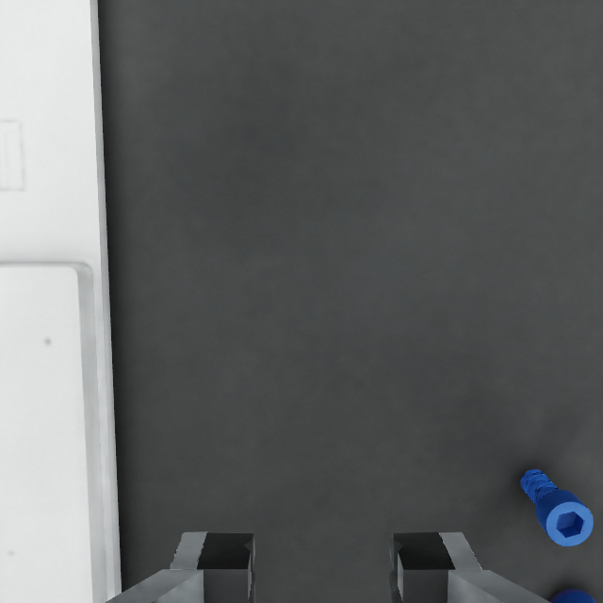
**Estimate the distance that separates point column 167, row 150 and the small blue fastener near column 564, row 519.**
~154 millimetres

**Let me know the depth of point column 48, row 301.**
~174 millimetres

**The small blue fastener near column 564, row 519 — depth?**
~178 millimetres

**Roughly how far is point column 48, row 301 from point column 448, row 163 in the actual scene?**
~120 millimetres

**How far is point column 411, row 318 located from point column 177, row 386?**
~75 millimetres

